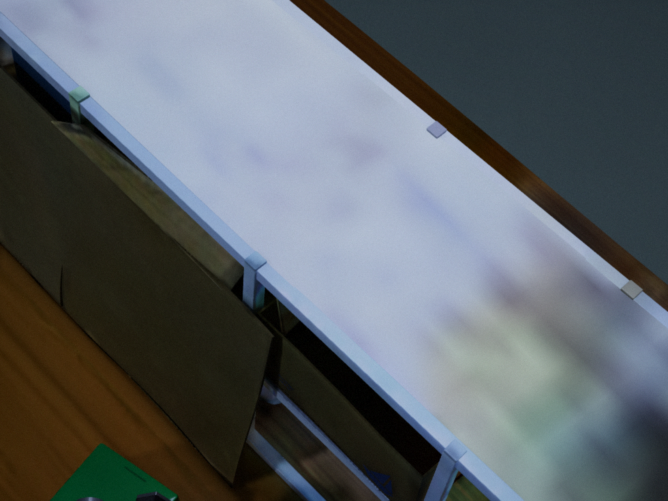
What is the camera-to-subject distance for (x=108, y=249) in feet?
7.544

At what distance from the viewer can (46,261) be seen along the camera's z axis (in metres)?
2.557

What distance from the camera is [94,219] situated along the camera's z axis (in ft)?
7.486

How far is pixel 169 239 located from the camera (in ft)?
6.906

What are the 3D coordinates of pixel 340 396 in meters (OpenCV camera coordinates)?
(0.011, 0.236, 1.968)

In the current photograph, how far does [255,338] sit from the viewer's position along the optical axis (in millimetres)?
2048

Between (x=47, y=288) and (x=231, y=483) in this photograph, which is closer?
(x=231, y=483)

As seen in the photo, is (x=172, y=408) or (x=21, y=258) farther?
(x=21, y=258)

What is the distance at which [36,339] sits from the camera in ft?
8.406

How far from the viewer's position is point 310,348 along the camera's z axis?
219.9 cm

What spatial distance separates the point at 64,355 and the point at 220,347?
521mm

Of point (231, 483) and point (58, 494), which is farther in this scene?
point (231, 483)

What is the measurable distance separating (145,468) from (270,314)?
0.542m

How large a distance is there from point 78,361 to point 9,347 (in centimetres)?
14.8

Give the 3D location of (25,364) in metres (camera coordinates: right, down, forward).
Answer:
(-0.639, 0.237, 2.527)

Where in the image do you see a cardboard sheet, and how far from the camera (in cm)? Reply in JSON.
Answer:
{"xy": [212, 340], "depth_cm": 218.1}

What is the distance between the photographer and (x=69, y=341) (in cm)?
256.6

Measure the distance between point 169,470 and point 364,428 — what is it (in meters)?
0.620
